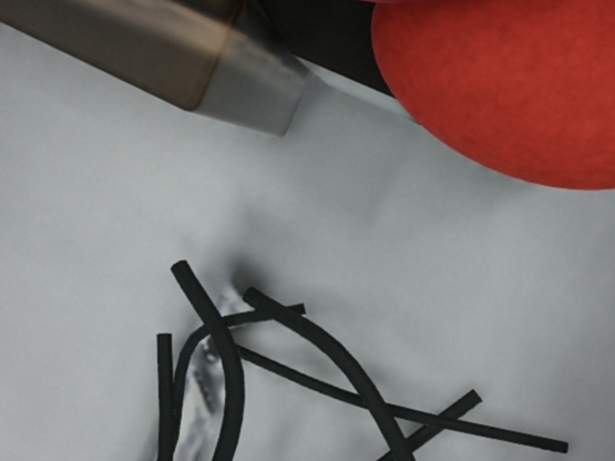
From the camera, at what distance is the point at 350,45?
21.3 cm

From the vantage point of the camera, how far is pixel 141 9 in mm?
190

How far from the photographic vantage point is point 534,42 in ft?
0.484

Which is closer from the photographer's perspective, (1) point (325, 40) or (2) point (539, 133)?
(2) point (539, 133)

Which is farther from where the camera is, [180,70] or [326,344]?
[326,344]

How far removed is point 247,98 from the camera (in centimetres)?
22.3

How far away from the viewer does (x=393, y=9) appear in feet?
0.542

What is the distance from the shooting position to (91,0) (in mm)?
192

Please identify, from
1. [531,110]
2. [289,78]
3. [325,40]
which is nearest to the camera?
[531,110]

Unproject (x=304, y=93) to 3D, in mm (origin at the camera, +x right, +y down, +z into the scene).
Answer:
(-1, -50, 282)

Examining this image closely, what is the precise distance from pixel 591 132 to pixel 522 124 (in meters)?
0.013

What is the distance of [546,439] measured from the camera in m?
0.270

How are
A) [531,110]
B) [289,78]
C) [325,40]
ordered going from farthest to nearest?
1. [289,78]
2. [325,40]
3. [531,110]

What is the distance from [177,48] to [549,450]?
188 millimetres

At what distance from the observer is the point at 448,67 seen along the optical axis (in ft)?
0.513

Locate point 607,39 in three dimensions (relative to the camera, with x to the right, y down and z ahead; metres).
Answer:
(0.058, -0.037, 0.146)

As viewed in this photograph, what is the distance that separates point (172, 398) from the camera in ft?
0.927

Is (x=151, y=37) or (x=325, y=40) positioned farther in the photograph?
(x=325, y=40)

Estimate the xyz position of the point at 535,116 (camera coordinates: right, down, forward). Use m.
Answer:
(0.046, -0.023, 0.152)

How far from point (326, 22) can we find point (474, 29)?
0.071m

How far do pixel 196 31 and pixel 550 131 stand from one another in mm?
88

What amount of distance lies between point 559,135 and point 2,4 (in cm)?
14.1

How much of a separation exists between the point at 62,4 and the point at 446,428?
7.28 inches
